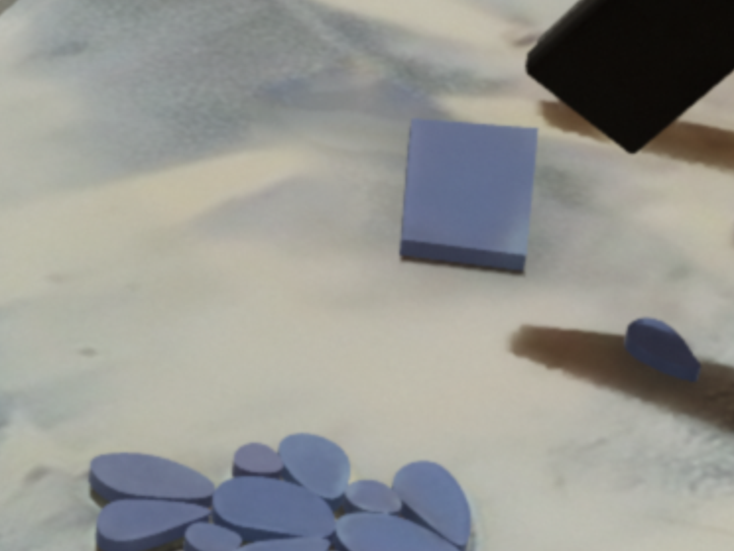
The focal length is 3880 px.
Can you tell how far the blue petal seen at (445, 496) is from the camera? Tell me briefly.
Looks like 54.7 cm.
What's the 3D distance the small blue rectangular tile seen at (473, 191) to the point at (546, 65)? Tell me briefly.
Straight line: 5.2 cm.
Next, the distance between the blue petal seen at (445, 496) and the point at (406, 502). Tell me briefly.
Close to 0.6 cm.
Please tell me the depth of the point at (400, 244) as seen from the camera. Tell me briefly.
Estimated at 59.8 cm.
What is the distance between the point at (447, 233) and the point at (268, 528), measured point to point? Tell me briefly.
About 7.9 cm, straight-line.
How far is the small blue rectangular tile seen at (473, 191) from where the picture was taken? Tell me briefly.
60.8 cm or so.
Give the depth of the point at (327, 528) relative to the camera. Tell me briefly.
Roughly 53.7 cm from the viewpoint.
